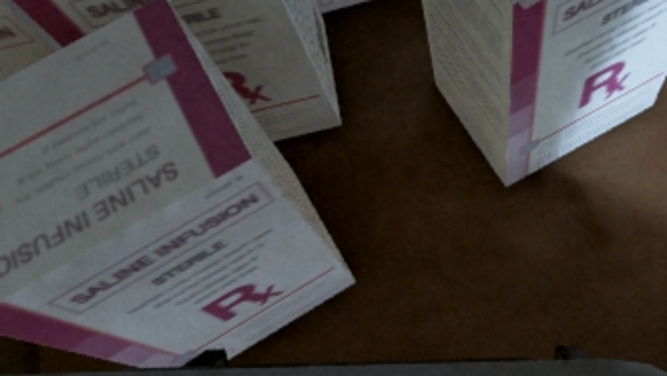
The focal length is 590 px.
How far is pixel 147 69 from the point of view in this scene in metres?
0.164

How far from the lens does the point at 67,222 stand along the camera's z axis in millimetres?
150

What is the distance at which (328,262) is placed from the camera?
0.213m

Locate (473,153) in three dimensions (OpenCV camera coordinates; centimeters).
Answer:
(6.3, -1.5, 25.3)

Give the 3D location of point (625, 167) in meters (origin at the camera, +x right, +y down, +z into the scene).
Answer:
(0.124, -0.009, 0.232)

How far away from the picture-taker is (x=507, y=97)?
183 millimetres

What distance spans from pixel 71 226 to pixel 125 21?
0.060m

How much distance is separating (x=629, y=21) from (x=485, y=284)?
0.363 feet

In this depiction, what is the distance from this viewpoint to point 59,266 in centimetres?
14.5

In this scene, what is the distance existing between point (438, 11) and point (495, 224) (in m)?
0.088

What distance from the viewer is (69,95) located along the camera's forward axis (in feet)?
0.548

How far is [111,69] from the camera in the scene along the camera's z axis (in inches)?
6.58

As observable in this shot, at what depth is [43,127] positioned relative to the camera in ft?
0.539

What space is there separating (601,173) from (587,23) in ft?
0.294

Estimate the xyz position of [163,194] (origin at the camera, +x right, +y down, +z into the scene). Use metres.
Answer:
(-0.038, 0.002, 0.147)

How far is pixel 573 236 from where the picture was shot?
226 millimetres
